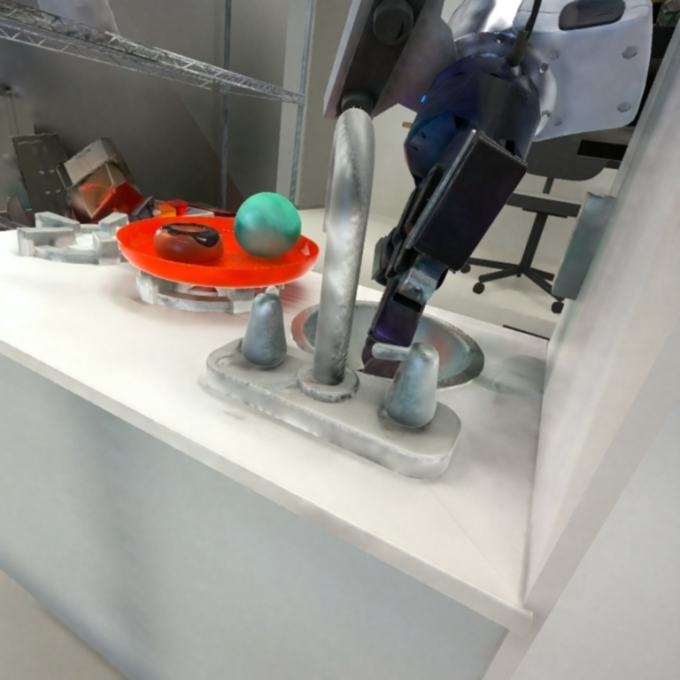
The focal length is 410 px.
> Can you estimate how far the toy faucet near column 316, row 405 is from the toy tap knob near column 416, row 386?
5.5 cm
> Can you estimate how far the surface at column 465, row 463 is from the green toy near column 272, row 232?
26.6 cm
> Can you estimate how far the surface at column 156, row 613 is from the surface at column 314, row 260?
32.1 cm
> Can you estimate how far the surface at column 401, row 245 is from the surface at column 643, row 42?
15.9 cm
